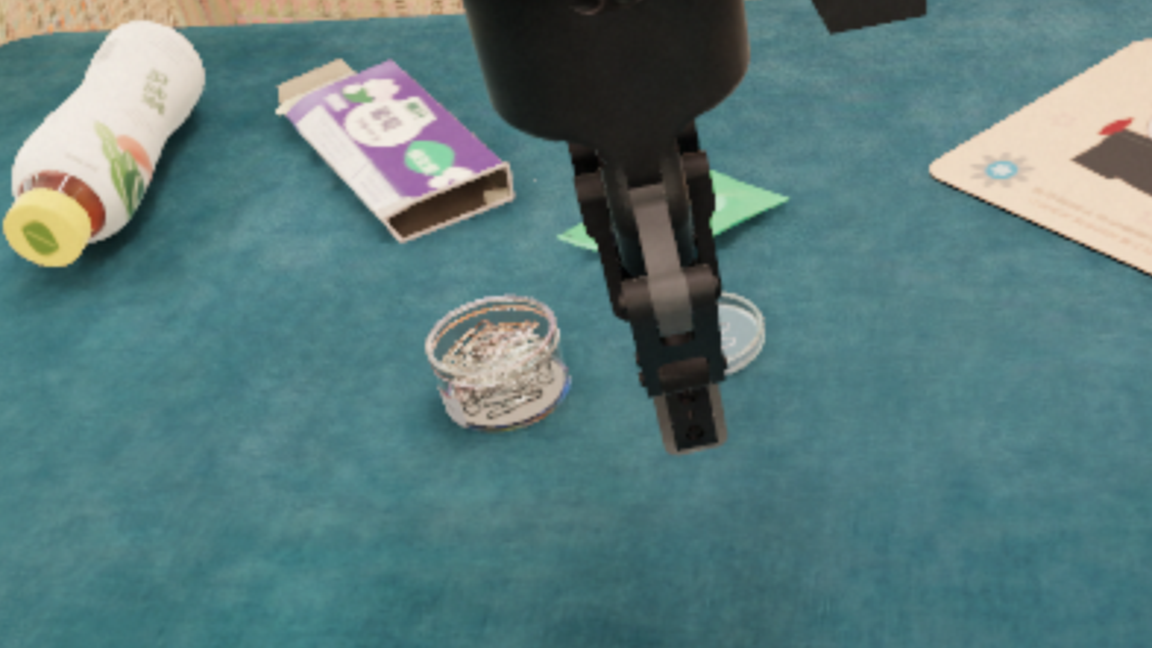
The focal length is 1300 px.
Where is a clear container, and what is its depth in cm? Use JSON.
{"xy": [514, 409], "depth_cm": 58.2}
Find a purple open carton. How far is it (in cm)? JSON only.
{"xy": [417, 194], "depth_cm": 71.5}
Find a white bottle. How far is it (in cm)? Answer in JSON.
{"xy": [112, 133], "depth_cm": 73.9}
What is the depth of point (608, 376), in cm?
61.1
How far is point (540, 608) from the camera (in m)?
0.507
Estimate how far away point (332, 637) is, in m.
0.507
